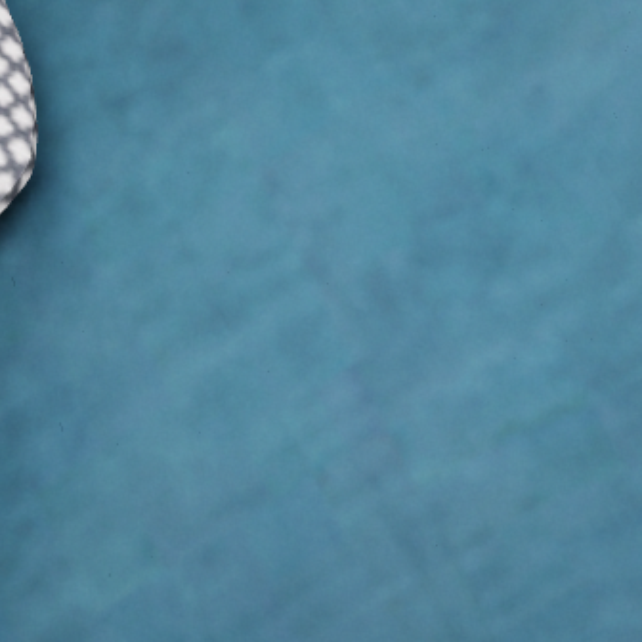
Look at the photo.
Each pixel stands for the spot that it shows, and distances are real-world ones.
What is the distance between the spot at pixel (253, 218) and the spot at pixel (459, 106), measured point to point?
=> 3.1 centimetres.
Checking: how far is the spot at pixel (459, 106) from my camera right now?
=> 9.0 centimetres.
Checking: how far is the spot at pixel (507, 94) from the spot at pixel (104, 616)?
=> 8.7 centimetres.
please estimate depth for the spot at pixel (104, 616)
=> 7.9 centimetres.
